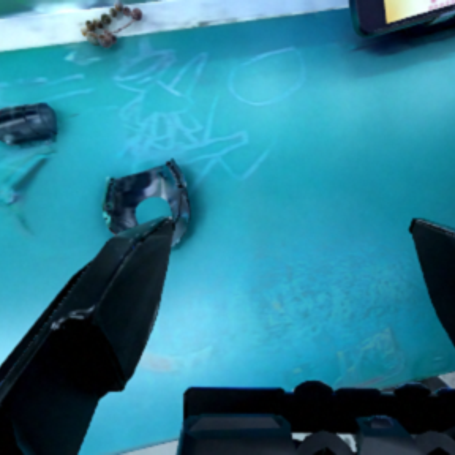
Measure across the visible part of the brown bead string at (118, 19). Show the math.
True size ~ 5.0 cm
Endpoints: (87, 40), (136, 8)
Size in the image = sqrt((136 - 87)**2 + (40 - 8)**2) = 59 px
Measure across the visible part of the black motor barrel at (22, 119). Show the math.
True size ~ 2.7 cm
Endpoints: (20, 104), (26, 143)
Size in the image = sqrt((26 - 20)**2 + (143 - 104)**2) = 39 px
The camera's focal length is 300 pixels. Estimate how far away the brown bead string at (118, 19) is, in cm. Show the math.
Depth = focal length * true size / size in the image = 300 * 5.0 / 59 = 25.4 cm
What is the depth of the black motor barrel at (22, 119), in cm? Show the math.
Depth = focal length * true size / size in the image = 300 * 2.7 / 39 = 20.8 cm
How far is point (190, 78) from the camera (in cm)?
24.2
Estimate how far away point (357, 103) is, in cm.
23.8
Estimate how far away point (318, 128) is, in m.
0.229
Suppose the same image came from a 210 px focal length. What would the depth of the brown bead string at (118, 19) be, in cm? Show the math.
Depth = focal length * true size / size in the image = 210 * 5.0 / 59 = 17.8 cm
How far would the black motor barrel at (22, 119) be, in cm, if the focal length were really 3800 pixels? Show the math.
Depth = focal length * true size / size in the image = 3800 * 2.7 / 39 = 263.1 cm
